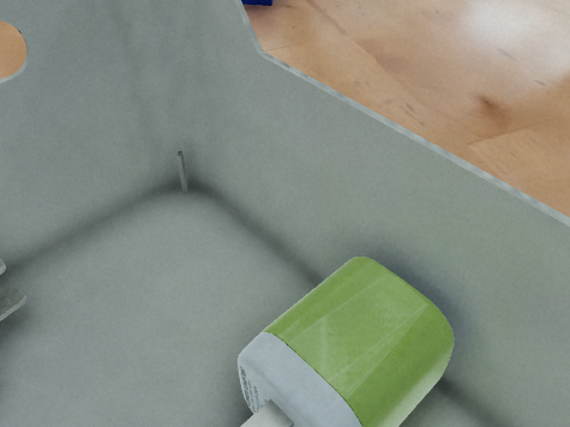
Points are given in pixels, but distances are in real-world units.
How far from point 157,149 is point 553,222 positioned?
11.7 cm

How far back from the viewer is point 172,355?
127 millimetres

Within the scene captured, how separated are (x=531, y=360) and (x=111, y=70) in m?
0.125

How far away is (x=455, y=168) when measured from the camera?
0.299 feet

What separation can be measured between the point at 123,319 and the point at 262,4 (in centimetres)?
20.0

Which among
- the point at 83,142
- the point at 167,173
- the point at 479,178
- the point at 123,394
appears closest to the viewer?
the point at 479,178

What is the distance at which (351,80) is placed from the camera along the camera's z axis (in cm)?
22.0

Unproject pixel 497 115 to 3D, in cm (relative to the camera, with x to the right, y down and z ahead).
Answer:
(8.5, -3.9, 20.0)

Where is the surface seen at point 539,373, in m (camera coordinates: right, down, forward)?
(0.049, 0.031, 0.097)

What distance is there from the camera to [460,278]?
0.102m

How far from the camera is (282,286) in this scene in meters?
0.141

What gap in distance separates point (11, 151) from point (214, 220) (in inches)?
2.26

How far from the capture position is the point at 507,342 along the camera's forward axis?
0.326 feet

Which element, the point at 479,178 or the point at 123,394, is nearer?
the point at 479,178

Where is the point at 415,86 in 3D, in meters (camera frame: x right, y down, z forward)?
(0.056, -0.055, 0.216)

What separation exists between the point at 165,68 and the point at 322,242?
0.218ft

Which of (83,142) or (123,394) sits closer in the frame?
(123,394)

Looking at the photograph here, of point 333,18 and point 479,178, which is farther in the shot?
point 333,18

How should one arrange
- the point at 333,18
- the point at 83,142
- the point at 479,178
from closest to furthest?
the point at 479,178 → the point at 83,142 → the point at 333,18

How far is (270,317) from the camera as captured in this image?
0.440 ft

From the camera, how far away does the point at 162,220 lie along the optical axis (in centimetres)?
16.0

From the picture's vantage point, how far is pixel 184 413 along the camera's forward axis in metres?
0.117

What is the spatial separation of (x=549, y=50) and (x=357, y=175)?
0.180 meters
